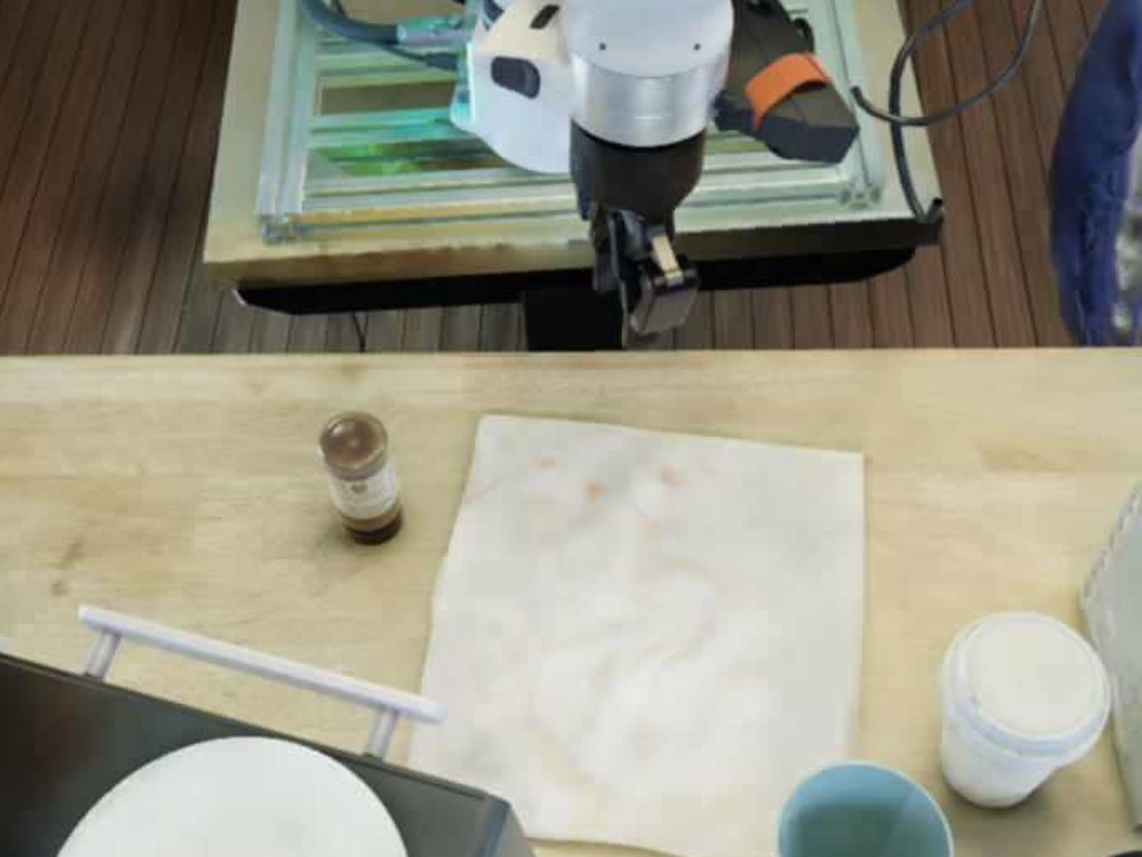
Q1. I'd like to know the width of the spice bottle at (x=377, y=489). (Unit: centimetres) Digits only.
A1. 4.3

Q2. The spice bottle at (x=377, y=489) or the white lidded cup at (x=1006, y=687), which one's closer?
A2. white lidded cup

Q3. What is the distance between the camera and the teal cup at (x=894, y=842) in centimetres? Digits only.
A3. 84.1

